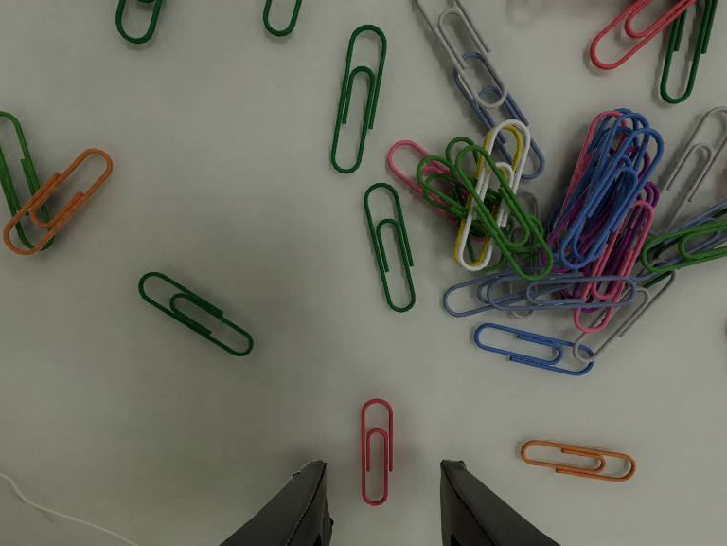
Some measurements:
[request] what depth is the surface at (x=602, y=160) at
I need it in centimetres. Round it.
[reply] 7 cm
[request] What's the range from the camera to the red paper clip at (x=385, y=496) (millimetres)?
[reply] 97 mm
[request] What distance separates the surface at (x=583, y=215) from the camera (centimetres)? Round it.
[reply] 7 cm
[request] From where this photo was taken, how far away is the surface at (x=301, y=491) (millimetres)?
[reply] 65 mm
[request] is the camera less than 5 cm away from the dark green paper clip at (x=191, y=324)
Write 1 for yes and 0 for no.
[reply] 0
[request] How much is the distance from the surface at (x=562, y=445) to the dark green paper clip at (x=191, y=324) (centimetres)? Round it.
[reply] 10 cm
